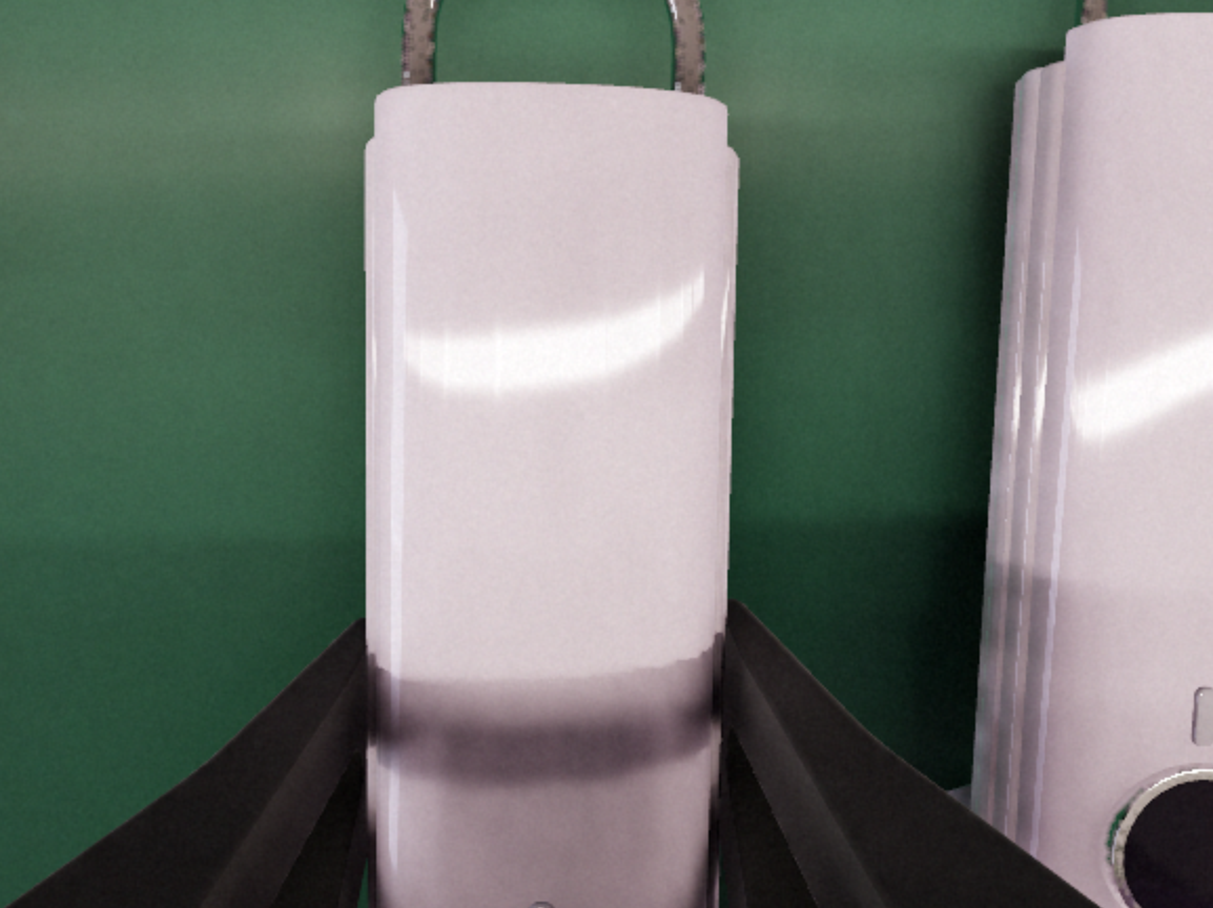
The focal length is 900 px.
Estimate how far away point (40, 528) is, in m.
0.136
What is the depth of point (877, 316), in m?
0.135
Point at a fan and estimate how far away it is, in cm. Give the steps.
Pixel: (484, 728)
Edges: (366, 521), (728, 521)
Apparent size = 728 − 366 = 362 px
Actual size ≈ 3.8 cm
Depth = focal length × actual size ÷ apparent size = 900 × 3.8 ÷ 362 = 9.4 cm
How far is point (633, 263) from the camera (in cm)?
8.6
